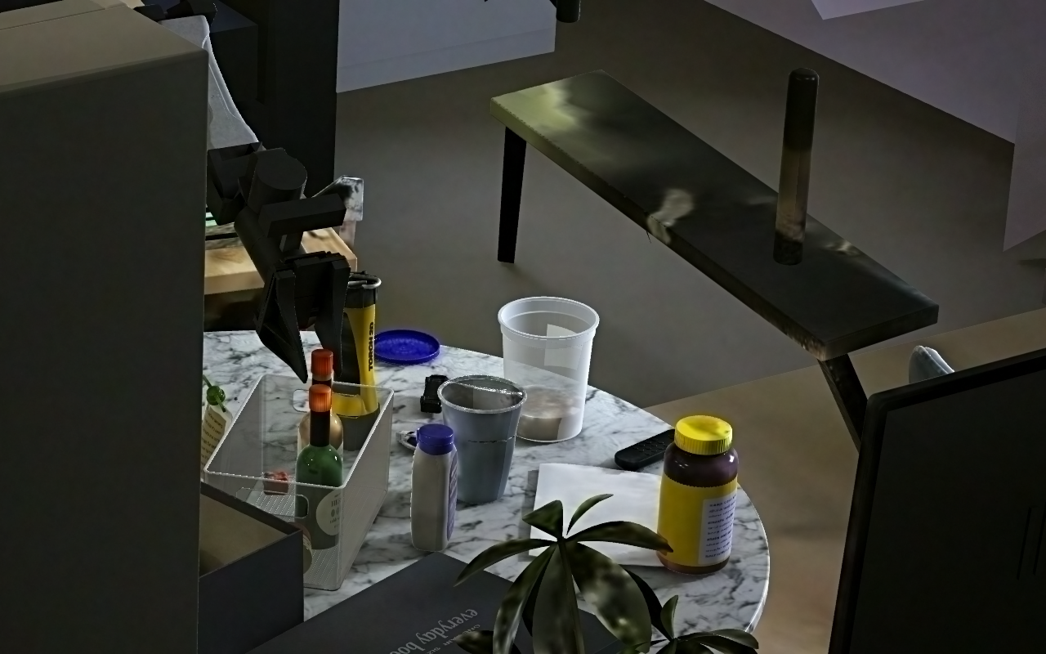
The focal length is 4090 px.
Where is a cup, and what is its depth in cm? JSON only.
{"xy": [477, 443], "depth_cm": 448.0}
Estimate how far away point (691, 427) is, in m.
4.36
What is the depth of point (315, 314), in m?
4.49
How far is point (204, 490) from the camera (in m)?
4.26
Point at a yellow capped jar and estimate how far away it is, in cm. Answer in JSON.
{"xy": [695, 494], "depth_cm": 434.7}
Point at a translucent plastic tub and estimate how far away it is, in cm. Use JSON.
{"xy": [545, 356], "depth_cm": 461.8}
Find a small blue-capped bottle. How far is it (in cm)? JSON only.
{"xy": [431, 489], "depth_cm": 437.3}
